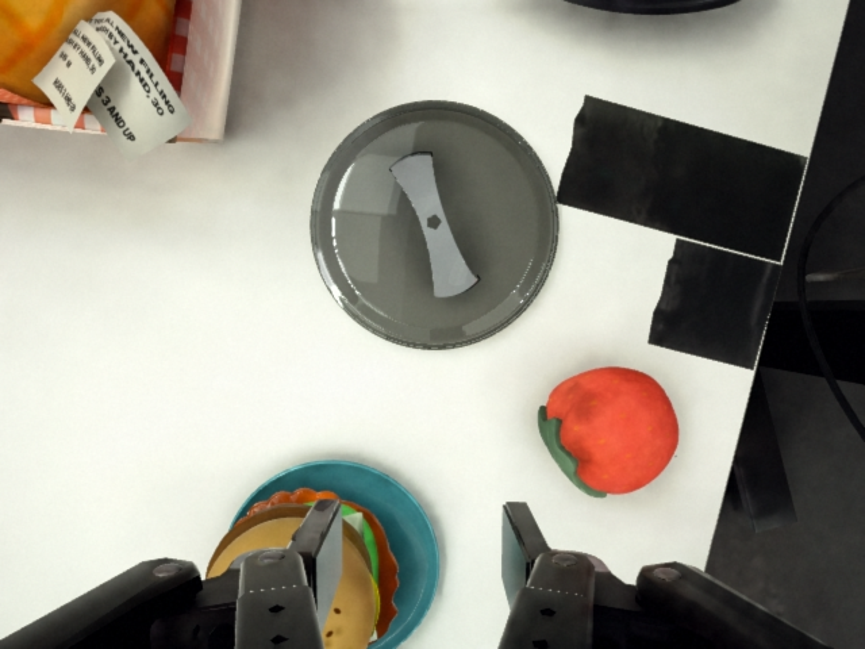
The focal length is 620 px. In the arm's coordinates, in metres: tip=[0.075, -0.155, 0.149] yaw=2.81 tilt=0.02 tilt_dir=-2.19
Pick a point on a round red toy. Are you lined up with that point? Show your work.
Round red toy: pixel (594, 417)
Where the gripper would land: (424, 442)
Gap right in the image ≈ 0.066 m
Gap up in the image ≈ 0.020 m
Image right, in the arm's axes = (cos(yaw), sin(yaw)) = (cos(2.81), sin(2.81)) = (-0.946, 0.326)
Image up, in the arm's axes = (-sin(yaw), cos(yaw)) = (-0.326, -0.946)
Move = gap right · image right + gap up · image up = 0.066 · (-0.946, 0.326) + 0.020 · (-0.326, -0.946) = (-0.069, 0.003) m
Target = tip + move = (0.075, -0.155) + (-0.069, 0.003) = (0.006, -0.152) m
Distance to move = √((-0.069)² + 0.003²) = 0.069 m
Lined up (within 0.02 m)? 0.069 ≥ 0.02, so no
